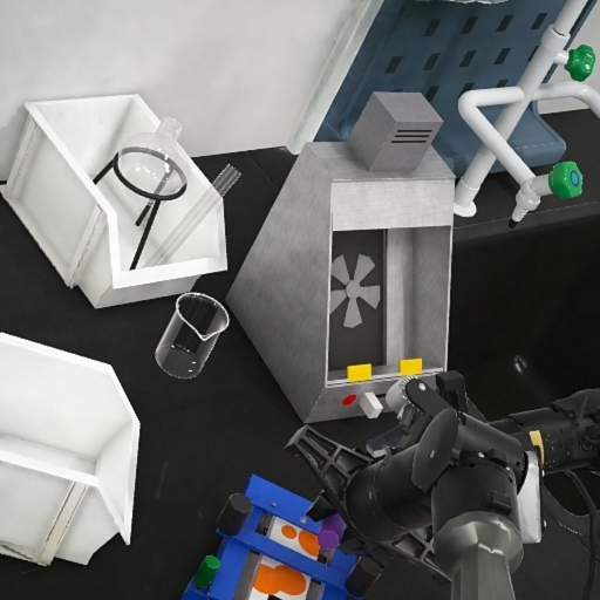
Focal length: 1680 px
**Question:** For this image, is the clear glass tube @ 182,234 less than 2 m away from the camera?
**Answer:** yes

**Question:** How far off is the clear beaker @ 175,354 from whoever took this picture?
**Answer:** approximately 1.67 m

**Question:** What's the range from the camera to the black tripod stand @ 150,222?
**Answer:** approximately 1.70 m

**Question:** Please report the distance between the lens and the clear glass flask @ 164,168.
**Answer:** approximately 1.67 m

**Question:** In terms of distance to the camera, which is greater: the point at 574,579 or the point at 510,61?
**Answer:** the point at 510,61

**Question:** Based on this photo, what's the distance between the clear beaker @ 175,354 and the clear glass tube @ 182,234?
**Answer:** approximately 0.14 m

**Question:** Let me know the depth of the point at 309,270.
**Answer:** approximately 1.69 m

